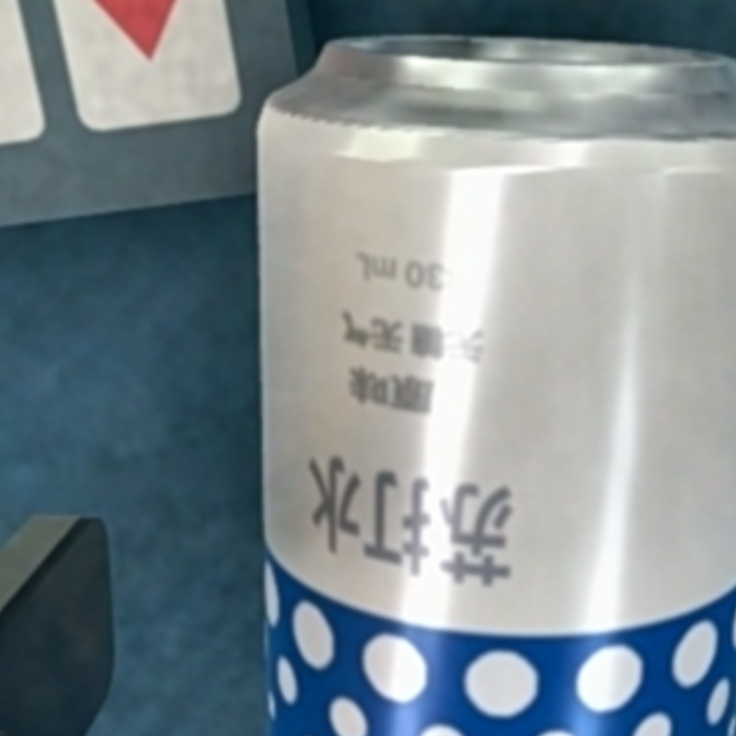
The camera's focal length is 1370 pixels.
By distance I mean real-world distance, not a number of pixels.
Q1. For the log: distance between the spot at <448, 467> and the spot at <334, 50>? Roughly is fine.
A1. 5 cm

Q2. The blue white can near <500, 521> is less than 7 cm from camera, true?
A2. Nope

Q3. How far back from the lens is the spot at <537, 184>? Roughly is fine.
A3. 14 cm

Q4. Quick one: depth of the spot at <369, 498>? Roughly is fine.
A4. 15 cm

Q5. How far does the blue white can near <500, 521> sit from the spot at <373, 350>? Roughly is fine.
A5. 2 cm

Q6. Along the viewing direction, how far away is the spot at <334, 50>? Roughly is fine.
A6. 16 cm

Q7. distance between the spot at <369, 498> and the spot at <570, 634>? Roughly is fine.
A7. 3 cm

